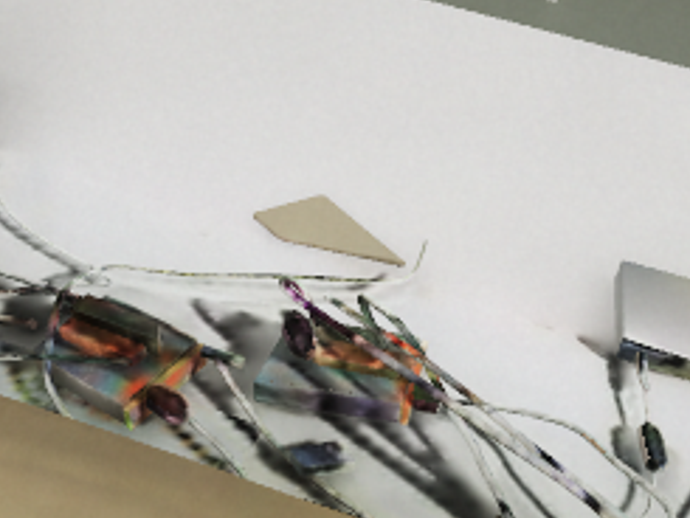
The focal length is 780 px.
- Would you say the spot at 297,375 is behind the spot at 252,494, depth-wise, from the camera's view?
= Yes.
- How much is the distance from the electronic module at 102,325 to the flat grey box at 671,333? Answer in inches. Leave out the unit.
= 14.9
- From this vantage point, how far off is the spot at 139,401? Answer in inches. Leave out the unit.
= 18.4
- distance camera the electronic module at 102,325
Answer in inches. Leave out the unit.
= 19.4
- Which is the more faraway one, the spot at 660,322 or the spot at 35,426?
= spot at 660,322
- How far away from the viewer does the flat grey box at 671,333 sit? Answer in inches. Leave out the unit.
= 20.8
